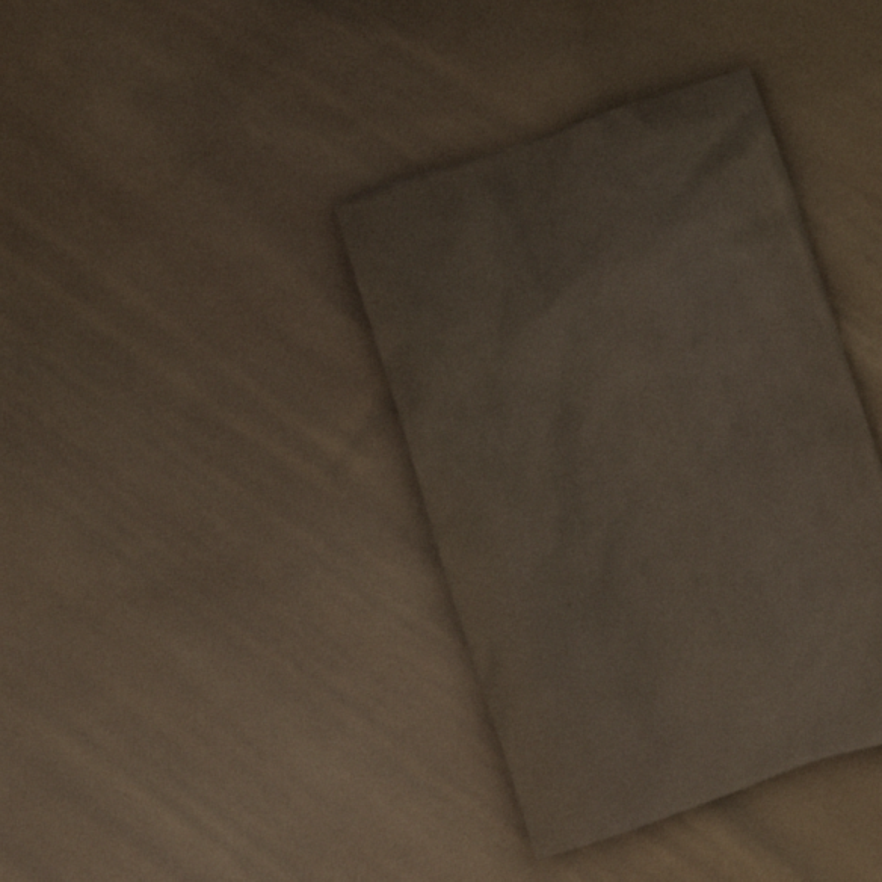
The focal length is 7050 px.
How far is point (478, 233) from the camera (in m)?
1.690
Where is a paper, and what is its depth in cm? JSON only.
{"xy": [668, 604], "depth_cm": 166.9}
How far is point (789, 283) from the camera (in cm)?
168.1
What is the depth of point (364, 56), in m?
1.701
